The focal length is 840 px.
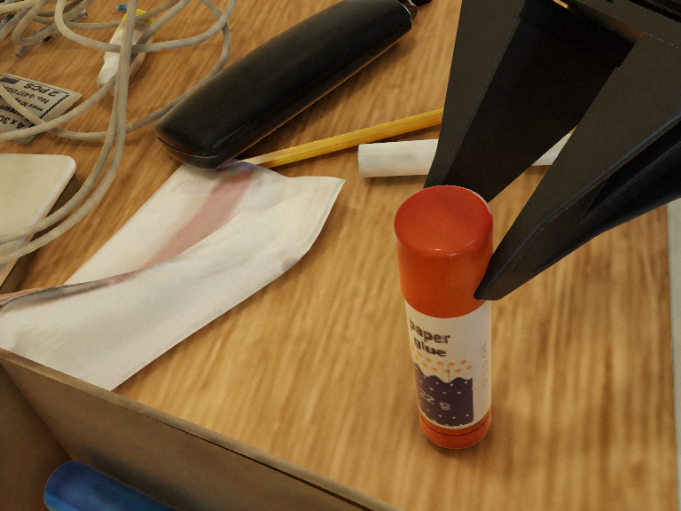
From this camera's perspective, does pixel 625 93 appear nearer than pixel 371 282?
Yes

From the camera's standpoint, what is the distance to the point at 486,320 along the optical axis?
24.6cm

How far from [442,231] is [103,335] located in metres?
0.175

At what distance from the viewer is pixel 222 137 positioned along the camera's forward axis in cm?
41.2

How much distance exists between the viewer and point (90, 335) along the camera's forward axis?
33.6cm

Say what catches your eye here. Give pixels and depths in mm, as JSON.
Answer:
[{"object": "yellow pencil", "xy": [398, 129], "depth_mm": 424}, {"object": "glue stick", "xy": [452, 394], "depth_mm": 265}, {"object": "tangled cables", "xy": [126, 51], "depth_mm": 432}, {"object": "black glasses case", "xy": [288, 78], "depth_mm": 434}, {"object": "crumpled white packaging", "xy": [171, 239], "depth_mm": 396}]

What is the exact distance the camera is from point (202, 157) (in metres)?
0.414

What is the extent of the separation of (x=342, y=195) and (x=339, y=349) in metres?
0.094

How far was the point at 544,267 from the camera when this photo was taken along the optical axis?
238mm

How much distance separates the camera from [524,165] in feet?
0.861

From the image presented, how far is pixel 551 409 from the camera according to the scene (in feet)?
0.996

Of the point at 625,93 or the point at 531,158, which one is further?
the point at 531,158

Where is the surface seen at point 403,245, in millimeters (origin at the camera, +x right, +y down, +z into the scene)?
(16, -3, 221)

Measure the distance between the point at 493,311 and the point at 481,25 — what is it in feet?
0.460

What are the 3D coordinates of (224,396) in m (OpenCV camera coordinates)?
(-0.046, 0.055, 0.331)

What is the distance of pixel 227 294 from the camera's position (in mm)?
359

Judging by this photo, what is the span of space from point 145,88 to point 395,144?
0.601 feet

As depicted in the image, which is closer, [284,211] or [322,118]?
[284,211]
